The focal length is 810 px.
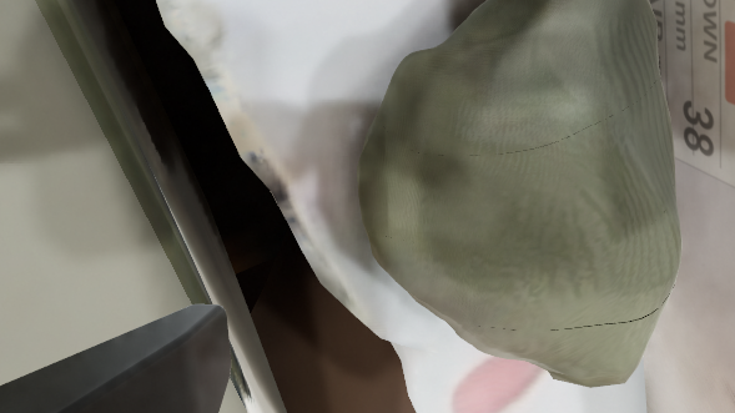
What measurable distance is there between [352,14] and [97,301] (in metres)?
0.112

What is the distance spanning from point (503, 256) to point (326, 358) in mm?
339

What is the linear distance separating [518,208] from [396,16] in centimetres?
6.1

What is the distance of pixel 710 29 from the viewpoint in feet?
0.605

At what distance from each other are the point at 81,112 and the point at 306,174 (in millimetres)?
60

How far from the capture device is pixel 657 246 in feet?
0.571

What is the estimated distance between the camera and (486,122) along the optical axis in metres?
0.166

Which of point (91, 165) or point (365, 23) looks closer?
point (365, 23)

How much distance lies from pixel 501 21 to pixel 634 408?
170 millimetres

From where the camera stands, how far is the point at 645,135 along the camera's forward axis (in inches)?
6.77

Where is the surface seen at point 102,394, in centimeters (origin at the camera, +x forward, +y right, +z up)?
(8.0, -2.5, -1.8)

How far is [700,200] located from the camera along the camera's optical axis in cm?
21.1

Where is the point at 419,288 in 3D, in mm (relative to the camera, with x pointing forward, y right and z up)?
(199, 13, -20)

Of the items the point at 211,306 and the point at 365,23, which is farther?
the point at 365,23

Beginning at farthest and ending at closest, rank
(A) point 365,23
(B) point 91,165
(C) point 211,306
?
(B) point 91,165
(A) point 365,23
(C) point 211,306

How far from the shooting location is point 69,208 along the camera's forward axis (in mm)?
228

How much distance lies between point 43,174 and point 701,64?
0.171 m

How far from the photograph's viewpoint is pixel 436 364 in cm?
24.8

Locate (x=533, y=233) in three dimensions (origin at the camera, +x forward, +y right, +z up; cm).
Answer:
(17.0, 3.5, -0.6)

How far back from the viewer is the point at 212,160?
0.719 m

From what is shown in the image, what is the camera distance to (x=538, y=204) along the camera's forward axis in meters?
0.165

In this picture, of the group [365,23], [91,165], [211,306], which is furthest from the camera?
[91,165]
